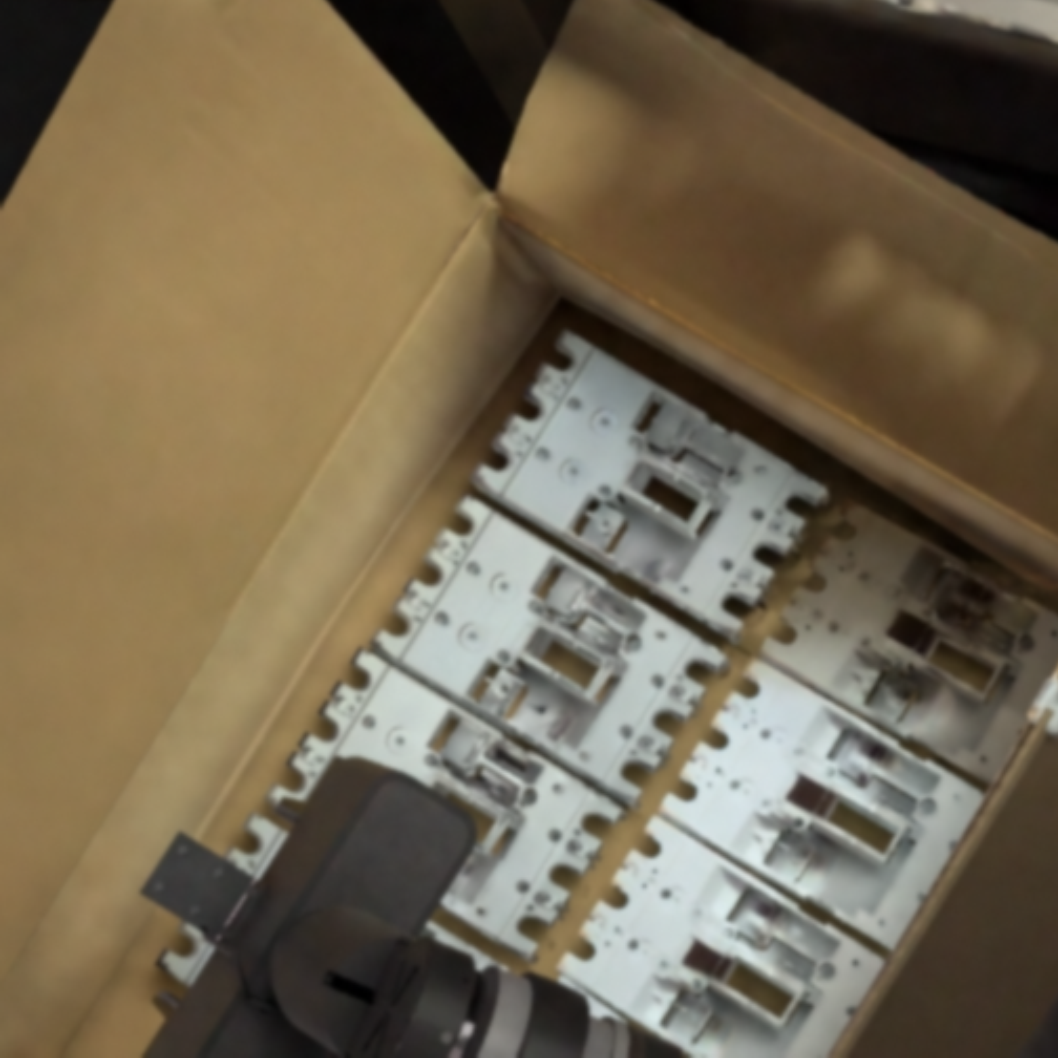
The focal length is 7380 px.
Q: Does the white plastic cover at (496, 559) measure wider than 0.04 m across?
[A] Yes
[B] No
A: [A] Yes
Q: Next: overall length of the white plastic cover at (496, 559).
[A] 0.18 m
[B] 0.11 m
A: [B] 0.11 m
Q: Looking at this photo, what's the depth of the white plastic cover at (496, 559)?
[A] 0.80 m
[B] 3.11 m
[C] 6.13 m
[D] 1.57 m
A: [B] 3.11 m
Q: Estimate the camera's range to the plastic cover at (870, 889).
[A] 6.65 m
[B] 1.44 m
[C] 3.09 m
A: [C] 3.09 m
